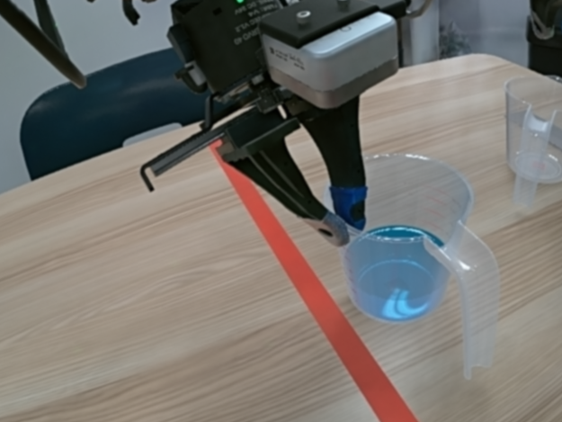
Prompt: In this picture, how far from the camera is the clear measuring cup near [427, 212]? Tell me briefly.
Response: Approximately 325 mm.

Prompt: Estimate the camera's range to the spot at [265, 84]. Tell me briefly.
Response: Its depth is about 238 mm.

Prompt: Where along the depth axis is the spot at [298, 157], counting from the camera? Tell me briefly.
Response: Roughly 523 mm.

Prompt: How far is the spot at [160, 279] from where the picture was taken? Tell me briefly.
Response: Approximately 385 mm.

